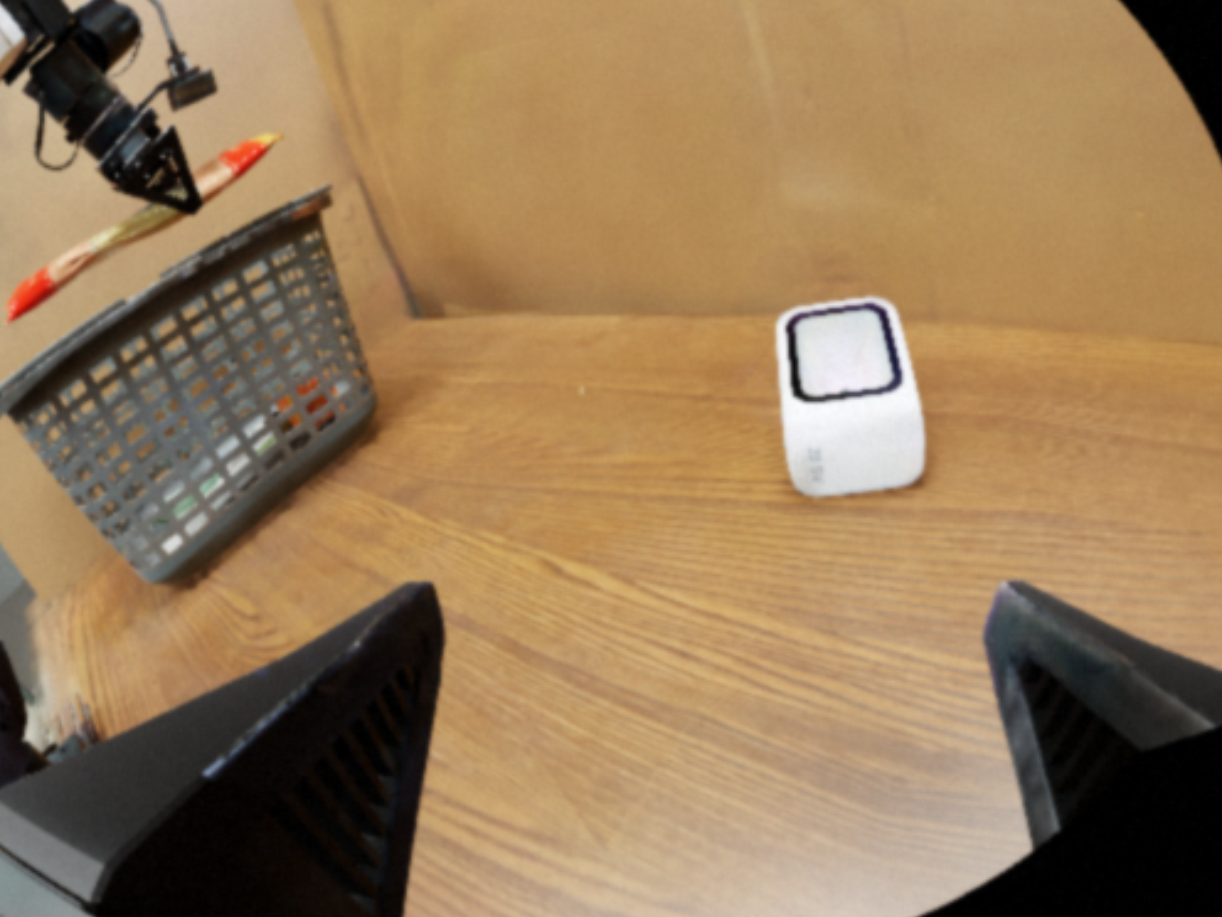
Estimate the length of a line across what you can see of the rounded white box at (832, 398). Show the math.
Actual span ≈ 8.8 cm
Endpoints: (781, 405), (916, 388)
Apparent span = √((916 − 781)² + (405 − 388)²) = 136 px
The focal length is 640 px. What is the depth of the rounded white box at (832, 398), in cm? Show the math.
Depth = focal length × actual span ÷ apparent span = 640 × 8.8 ÷ 136 = 41.4 cm
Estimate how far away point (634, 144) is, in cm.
63.6
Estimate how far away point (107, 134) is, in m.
0.337
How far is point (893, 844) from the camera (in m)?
0.221
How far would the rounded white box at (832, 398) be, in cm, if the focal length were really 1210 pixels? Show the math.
Depth = focal length × actual span ÷ apparent span = 1210 × 8.8 ÷ 136 = 78.3 cm
